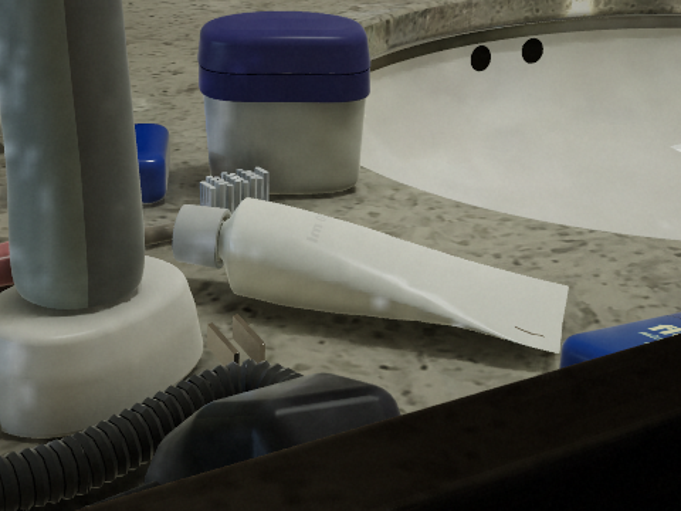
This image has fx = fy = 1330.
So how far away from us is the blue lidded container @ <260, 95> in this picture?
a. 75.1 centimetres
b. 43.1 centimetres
b
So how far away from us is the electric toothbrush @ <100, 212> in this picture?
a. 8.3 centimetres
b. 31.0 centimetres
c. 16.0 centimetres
b
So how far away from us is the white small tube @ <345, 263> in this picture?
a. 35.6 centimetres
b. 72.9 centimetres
a
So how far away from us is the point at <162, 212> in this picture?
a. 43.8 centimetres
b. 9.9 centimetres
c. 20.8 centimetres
a
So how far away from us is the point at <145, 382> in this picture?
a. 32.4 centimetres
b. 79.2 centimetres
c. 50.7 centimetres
a
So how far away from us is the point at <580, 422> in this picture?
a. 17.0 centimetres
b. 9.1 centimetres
a
